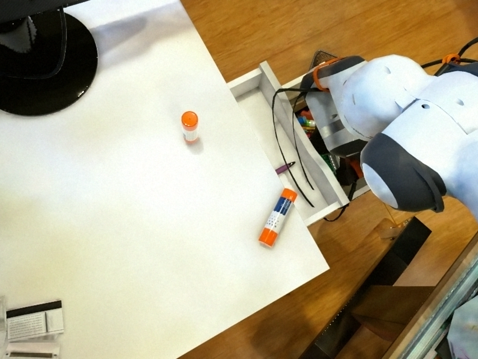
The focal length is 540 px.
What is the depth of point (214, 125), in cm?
98.0
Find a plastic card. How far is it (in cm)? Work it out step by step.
Pixel: (38, 313)
Edge pixels: (7, 325), (62, 315)
Apparent size = √((62 - 7)² + (325 - 315)²) = 56 px
True size ≈ 8.5 cm
Depth = focal length · true size / apparent size = 540 · 8.5 / 56 = 82.0 cm
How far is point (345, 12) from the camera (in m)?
1.88
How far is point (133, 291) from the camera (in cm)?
90.4
